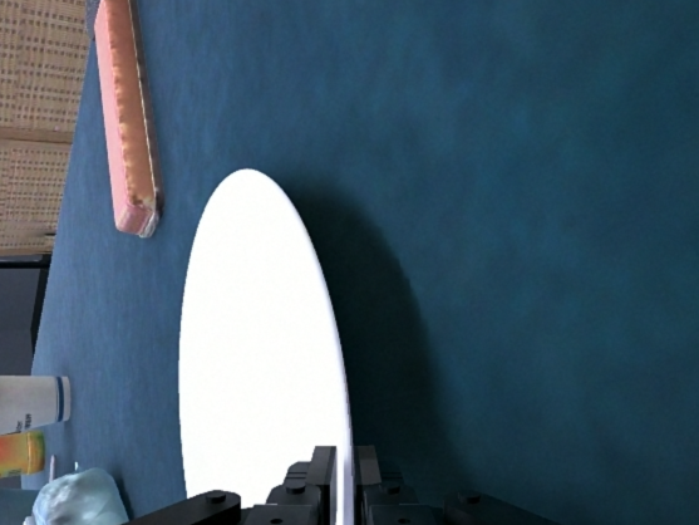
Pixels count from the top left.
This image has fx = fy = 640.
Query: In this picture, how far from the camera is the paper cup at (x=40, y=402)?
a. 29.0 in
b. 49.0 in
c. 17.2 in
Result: a. 29.0 in
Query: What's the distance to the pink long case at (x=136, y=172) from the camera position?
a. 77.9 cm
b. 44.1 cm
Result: b. 44.1 cm
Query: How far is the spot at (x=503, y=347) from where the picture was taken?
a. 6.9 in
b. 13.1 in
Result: a. 6.9 in
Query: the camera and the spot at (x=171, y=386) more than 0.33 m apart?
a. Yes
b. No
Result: a. Yes
